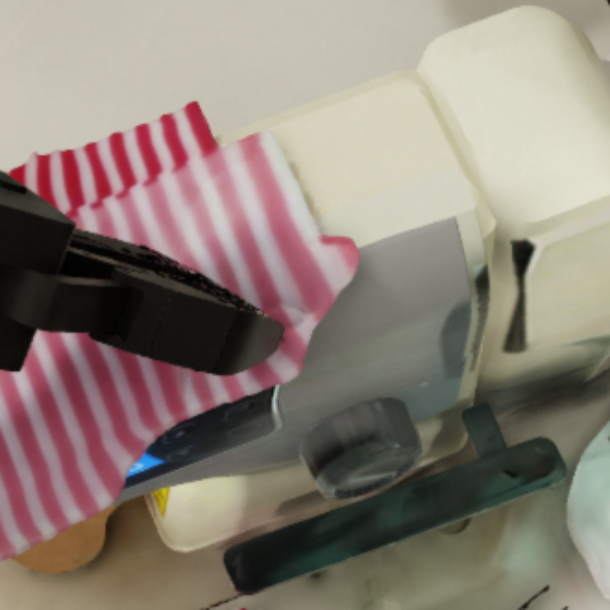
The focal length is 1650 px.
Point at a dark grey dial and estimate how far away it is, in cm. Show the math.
Pixel: (344, 468)
Endpoints: (308, 475), (413, 422)
Span in pixels = sqrt((413 - 308)^2 + (475 - 422)^2) = 118 px
Actual span ≈ 5.6 cm
Distance = focal length * actual span / span in pixels = 1650 * 5.6 / 118 = 78.3 cm
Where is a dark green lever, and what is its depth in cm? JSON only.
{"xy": [291, 555], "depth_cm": 82.7}
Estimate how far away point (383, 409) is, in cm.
77.7
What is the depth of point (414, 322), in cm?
72.4
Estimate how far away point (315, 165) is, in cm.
71.6
